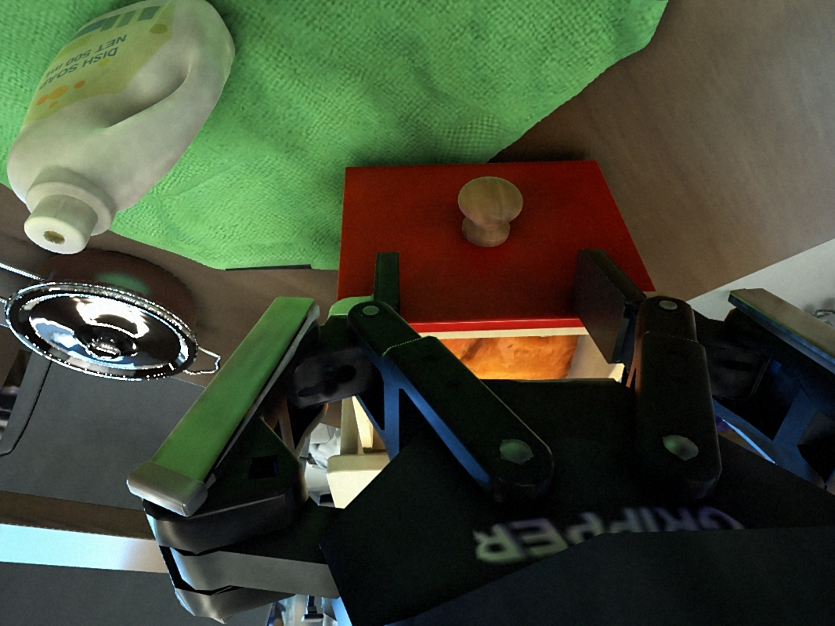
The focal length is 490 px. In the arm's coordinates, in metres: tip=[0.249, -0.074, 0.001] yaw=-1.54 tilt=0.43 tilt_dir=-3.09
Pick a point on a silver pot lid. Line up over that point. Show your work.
Silver pot lid: at (105, 341)
Going straight down, the gripper lands at: (476, 222)
Error right in the image ≈ -0.198 m
Error up in the image ≈ -0.108 m
Image right, in the arm's axes = (cos(yaw), sin(yaw)) = (cos(-1.54), sin(-1.54)) = (0.031, -1.000)
Image up, in the arm's axes = (-sin(yaw), cos(yaw)) = (1.000, 0.031)
Move = error right · image right + error up · image up = -0.198 · (0.031, -1.000) + (-0.108) · (1.000, 0.031) = (-0.114, 0.195) m
Target = tip + move = (0.249, -0.074) + (-0.114, 0.195) = (0.135, 0.121) m
Distance to move = √((-0.114)² + 0.195²) = 0.226 m
Lined up before moving (within 0.02 m)? 0.226 ≥ 0.02, so no
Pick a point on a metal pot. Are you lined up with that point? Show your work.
Metal pot: at (131, 283)
Going straight down, the gripper lands at: (476, 222)
Error right in the image ≈ -0.173 m
Error up in the image ≈ -0.075 m
Image right, in the arm's axes = (cos(yaw), sin(yaw)) = (cos(-1.54), sin(-1.54)) = (0.031, -1.000)
Image up, in the arm's axes = (-sin(yaw), cos(yaw)) = (1.000, 0.031)
Move = error right · image right + error up · image up = -0.173 · (0.031, -1.000) + (-0.075) · (1.000, 0.031) = (-0.080, 0.171) m
Target = tip + move = (0.249, -0.074) + (-0.080, 0.171) = (0.169, 0.097) m
Distance to move = √((-0.080)² + 0.171²) = 0.189 m
Lined up (within 0.02 m)? 0.189 ≥ 0.02, so no
